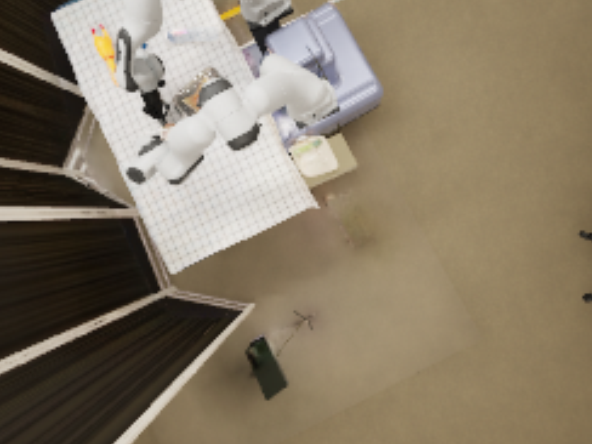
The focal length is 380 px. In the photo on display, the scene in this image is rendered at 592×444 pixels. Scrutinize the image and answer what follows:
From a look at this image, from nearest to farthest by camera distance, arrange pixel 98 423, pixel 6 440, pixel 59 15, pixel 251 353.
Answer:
pixel 6 440, pixel 98 423, pixel 59 15, pixel 251 353

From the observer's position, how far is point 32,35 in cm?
192.3

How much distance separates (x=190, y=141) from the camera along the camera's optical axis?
1.079 metres

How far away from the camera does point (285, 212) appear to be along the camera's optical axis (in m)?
1.677

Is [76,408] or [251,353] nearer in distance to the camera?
[76,408]

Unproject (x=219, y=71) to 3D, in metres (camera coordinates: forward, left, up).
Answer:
(1.688, 0.353, 0.697)

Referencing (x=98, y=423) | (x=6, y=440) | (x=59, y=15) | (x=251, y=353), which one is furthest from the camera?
(x=251, y=353)

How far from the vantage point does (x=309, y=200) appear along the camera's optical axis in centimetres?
168.3

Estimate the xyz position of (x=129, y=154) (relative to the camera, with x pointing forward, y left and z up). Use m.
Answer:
(1.749, 0.771, 0.326)

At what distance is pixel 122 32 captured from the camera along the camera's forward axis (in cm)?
119.2

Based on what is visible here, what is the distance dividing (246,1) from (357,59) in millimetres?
711

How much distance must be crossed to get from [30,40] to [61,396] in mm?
1764

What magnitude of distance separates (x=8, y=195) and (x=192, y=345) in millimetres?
1019

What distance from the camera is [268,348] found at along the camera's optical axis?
94.87 inches

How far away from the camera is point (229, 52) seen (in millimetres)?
1680

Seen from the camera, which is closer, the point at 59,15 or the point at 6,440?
the point at 6,440

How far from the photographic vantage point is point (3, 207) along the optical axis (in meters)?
1.502

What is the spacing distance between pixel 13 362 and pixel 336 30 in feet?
6.535

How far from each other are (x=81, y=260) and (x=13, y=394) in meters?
0.743

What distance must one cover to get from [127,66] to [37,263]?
872 millimetres

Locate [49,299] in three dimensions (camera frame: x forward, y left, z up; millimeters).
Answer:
(1552, 974, -293)

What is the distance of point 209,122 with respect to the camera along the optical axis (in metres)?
1.075
